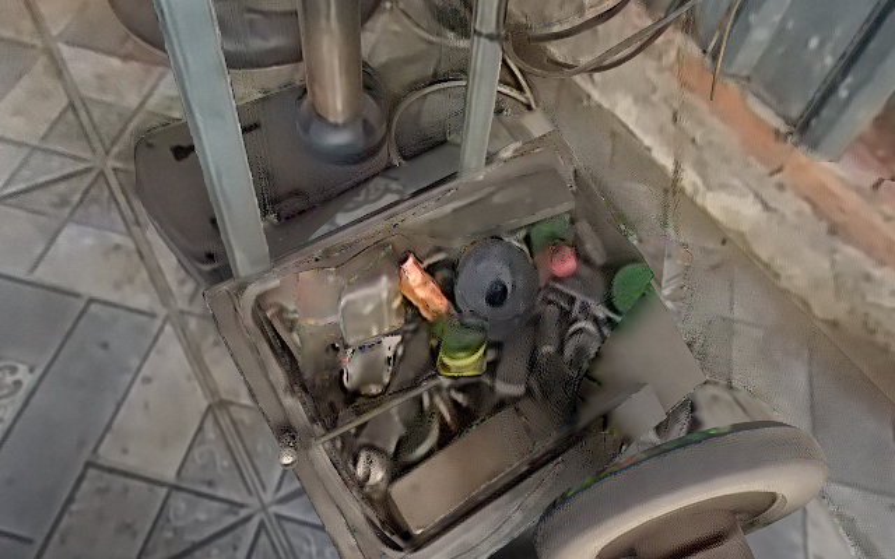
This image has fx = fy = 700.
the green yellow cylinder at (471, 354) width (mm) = 37
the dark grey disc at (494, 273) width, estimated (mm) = 69
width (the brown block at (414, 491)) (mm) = 41
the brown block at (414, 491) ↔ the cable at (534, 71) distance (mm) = 340
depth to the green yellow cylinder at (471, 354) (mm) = 548
